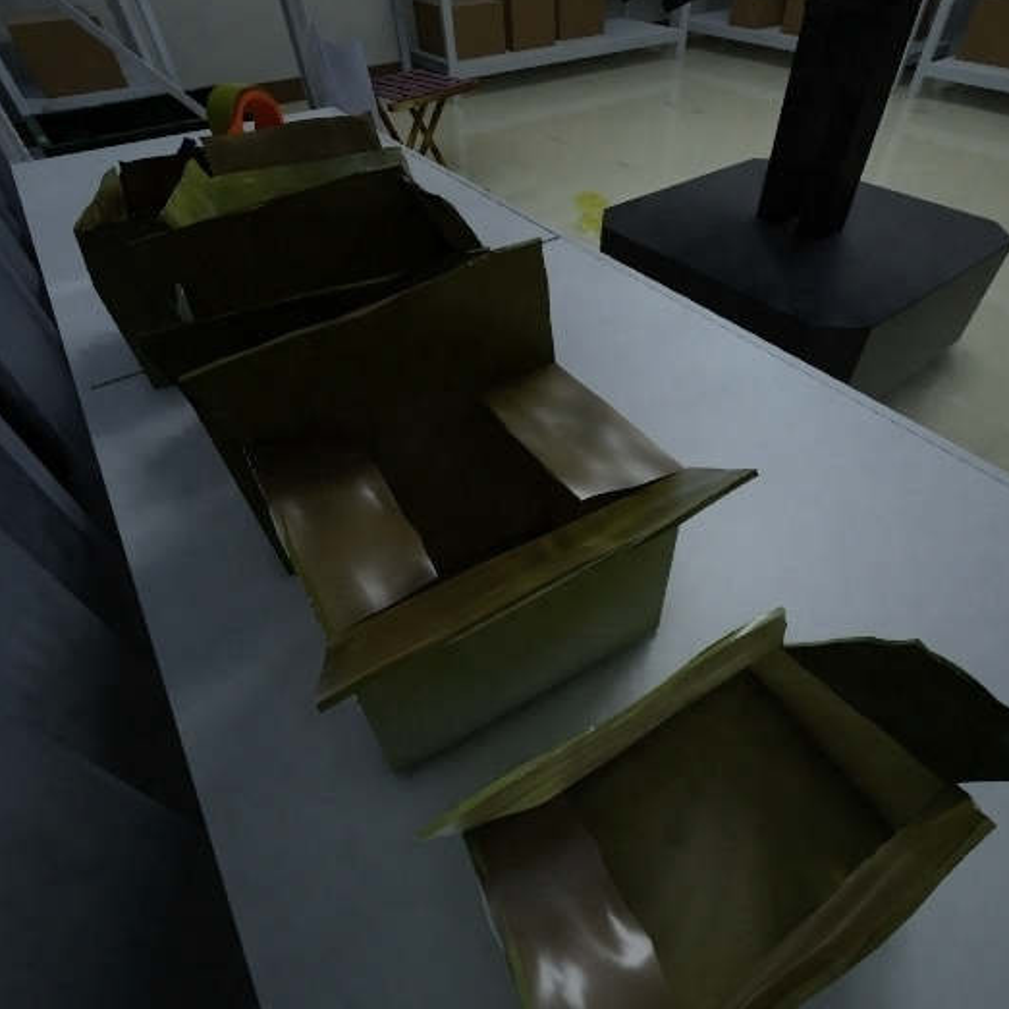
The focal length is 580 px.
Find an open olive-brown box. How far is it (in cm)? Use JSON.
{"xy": [637, 911], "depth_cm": 22.9}
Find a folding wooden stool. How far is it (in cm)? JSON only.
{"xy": [404, 78], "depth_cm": 169.8}
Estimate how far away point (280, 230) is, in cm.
31.3
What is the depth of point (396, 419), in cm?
26.1
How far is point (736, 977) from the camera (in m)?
0.215
